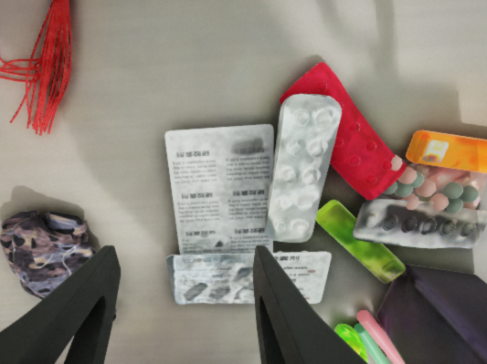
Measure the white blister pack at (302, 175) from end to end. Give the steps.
Real span ≈ 8.6 cm
Opposite edges: (292, 242), (315, 95)
Span in the image = √((315 − 292)² + (242 − 95)²) = 149 px
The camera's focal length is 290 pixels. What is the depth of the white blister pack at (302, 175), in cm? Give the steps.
Depth = focal length × real span / span in the image = 290 × 8.6 / 149 = 16.7 cm
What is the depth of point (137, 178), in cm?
18.1
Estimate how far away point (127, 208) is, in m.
0.188
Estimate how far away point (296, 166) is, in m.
0.161
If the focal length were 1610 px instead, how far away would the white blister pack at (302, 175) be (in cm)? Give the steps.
Depth = focal length × real span / span in the image = 1610 × 8.6 / 149 = 92.9 cm
